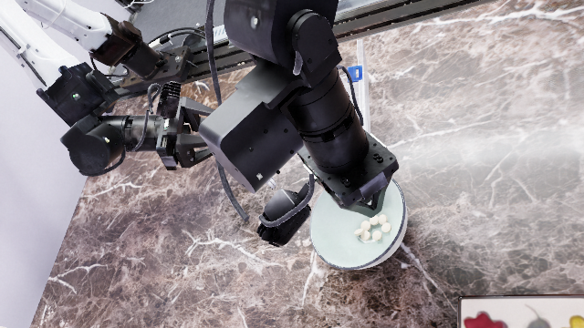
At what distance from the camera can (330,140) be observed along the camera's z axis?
45.7 centimetres

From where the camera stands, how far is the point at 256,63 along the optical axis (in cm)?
44.7

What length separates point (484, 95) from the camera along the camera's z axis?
0.627 meters

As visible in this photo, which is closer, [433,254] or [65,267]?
[433,254]

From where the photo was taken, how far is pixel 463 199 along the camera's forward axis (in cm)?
58.3

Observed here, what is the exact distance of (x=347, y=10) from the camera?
84.1 cm

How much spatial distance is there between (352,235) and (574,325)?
251mm

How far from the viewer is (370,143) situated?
49.9 centimetres

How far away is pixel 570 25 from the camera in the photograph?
1.971 feet

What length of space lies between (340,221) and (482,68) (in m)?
0.261

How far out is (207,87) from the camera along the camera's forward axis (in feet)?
3.238

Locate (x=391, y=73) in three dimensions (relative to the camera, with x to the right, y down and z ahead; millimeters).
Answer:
(141, -128, 730)

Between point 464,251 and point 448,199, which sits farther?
point 448,199

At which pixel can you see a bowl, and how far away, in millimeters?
(329, 248), 606 millimeters

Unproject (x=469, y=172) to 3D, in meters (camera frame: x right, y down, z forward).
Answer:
(0.204, 0.010, 0.593)

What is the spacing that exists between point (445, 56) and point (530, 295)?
0.337 m

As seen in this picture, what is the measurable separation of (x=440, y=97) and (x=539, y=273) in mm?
256

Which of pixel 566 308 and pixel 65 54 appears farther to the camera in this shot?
pixel 65 54
